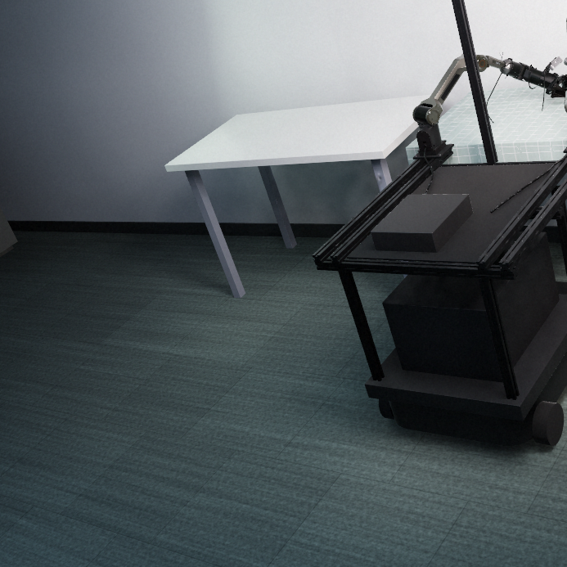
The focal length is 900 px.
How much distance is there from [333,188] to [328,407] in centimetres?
155.5

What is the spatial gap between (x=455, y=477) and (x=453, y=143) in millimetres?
1287

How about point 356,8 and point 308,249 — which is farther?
point 308,249

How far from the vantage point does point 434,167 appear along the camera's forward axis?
332.2 cm

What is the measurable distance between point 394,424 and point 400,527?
534mm

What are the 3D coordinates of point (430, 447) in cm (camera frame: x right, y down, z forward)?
(51.2, 56.9, 309.1)

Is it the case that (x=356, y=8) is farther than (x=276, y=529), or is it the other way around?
(x=356, y=8)

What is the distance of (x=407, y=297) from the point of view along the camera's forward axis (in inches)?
116.71

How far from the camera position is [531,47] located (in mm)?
3648

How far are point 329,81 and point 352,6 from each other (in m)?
0.408

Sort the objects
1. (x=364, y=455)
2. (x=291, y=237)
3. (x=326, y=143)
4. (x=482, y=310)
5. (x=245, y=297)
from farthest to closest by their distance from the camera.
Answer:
(x=291, y=237) > (x=245, y=297) > (x=326, y=143) > (x=364, y=455) > (x=482, y=310)

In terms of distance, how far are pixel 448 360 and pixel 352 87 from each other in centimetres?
179.8

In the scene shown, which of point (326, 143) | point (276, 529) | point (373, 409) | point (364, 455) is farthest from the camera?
point (326, 143)

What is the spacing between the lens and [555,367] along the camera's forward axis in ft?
9.619

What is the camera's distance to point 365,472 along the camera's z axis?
10.122ft

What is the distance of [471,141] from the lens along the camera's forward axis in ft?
11.146

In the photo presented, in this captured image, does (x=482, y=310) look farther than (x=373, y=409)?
No

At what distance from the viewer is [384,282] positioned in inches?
167.19

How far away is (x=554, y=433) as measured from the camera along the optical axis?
287.5 centimetres

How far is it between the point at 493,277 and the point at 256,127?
208.4 centimetres

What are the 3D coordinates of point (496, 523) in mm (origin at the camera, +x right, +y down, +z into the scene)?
(646, 728, 2683)

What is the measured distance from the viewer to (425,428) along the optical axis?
3.075 m

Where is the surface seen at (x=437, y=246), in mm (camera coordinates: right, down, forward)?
(470, -113, 2726)
